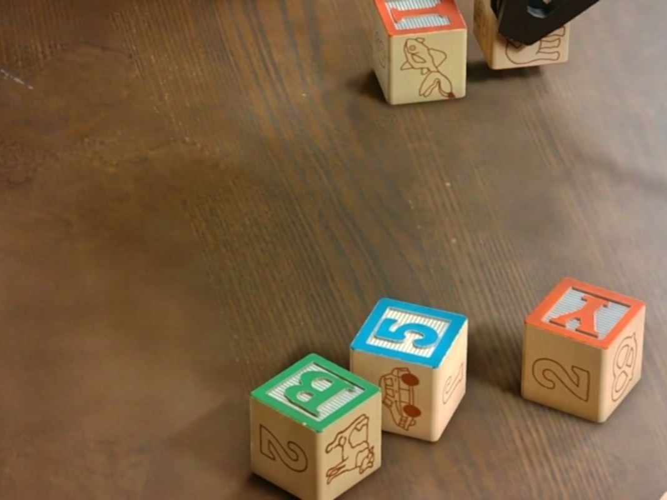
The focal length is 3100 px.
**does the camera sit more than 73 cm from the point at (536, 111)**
Yes

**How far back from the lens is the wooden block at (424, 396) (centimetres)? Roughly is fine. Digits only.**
97

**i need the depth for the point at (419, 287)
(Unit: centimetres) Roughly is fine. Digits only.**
105

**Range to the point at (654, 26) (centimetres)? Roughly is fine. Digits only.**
120

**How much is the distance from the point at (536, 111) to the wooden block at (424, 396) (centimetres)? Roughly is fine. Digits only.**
20

